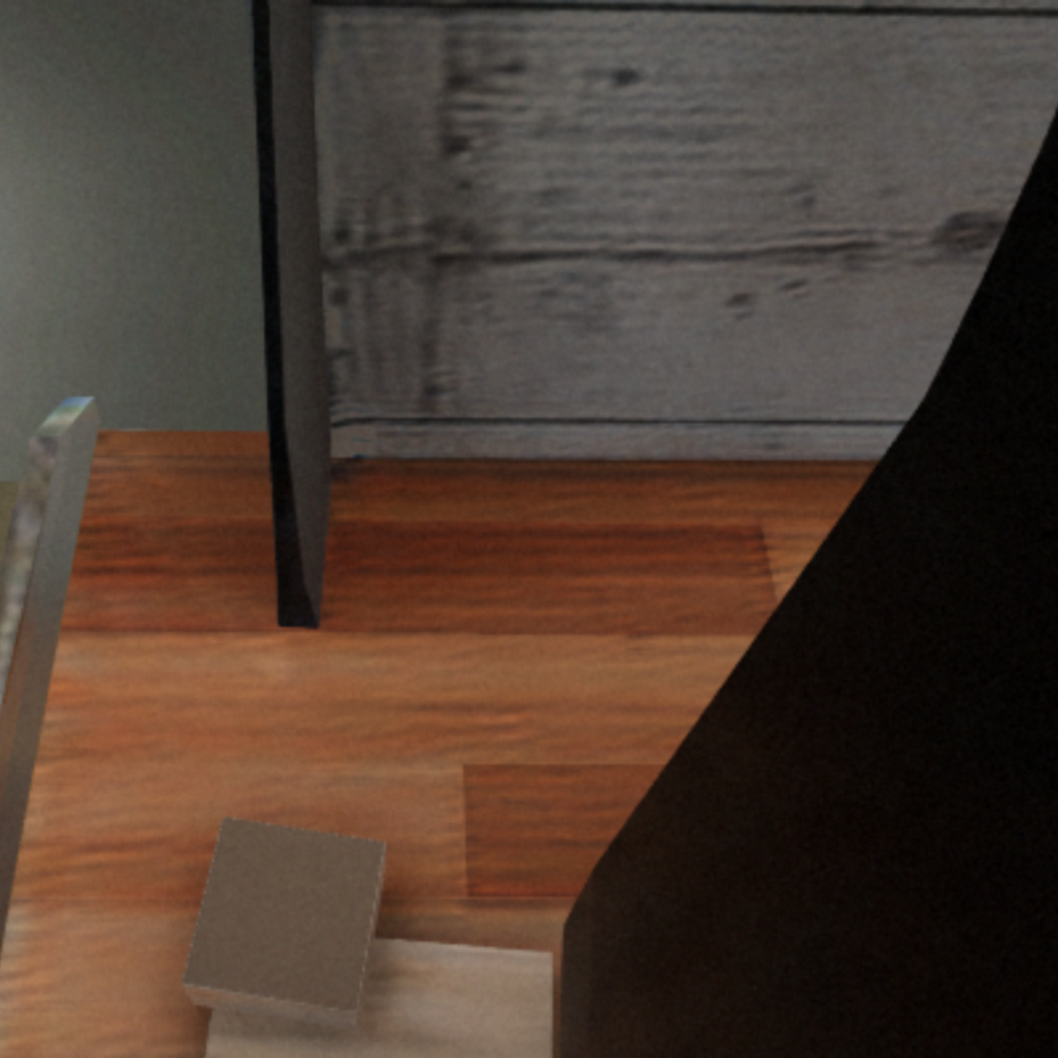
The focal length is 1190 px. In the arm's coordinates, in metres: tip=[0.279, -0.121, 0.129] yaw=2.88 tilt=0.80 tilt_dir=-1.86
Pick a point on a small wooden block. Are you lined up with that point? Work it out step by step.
Small wooden block: pixel (281, 895)
Where the gripper would land if it went straight down: below the image
Error right in the image ≈ -0.004 m
Error up in the image ≈ 0.037 m
Image right, in the arm's axes = (cos(yaw), sin(yaw)) = (cos(2.88), sin(2.88)) = (-0.966, 0.259)
Image up, in the arm's axes = (-sin(yaw), cos(yaw)) = (-0.259, -0.966)
Move = error right * image right + error up * image up = -0.004 * (-0.966, 0.259) + 0.037 * (-0.259, -0.966) = (-0.006, -0.037) m
New position = tip + move = (0.279, -0.121) + (-0.006, -0.037) = (0.273, -0.158) m
Length of the move = sqrt((-0.006)^2 + (-0.037)^2) = 0.037 m
Lined up (within 0.02 m)? 0.037 >= 0.02, so no
